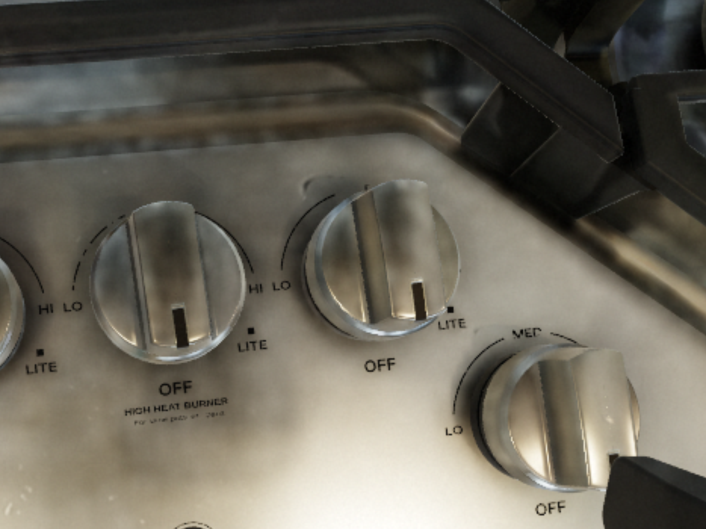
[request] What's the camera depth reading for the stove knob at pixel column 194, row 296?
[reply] 19.9 centimetres
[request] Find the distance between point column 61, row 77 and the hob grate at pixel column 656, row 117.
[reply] 19.1 centimetres
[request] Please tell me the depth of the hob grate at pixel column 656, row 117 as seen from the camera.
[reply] 25.1 centimetres
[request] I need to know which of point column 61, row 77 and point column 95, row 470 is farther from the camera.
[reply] Point column 61, row 77
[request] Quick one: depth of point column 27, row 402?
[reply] 22.1 centimetres
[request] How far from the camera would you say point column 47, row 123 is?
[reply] 27.1 centimetres
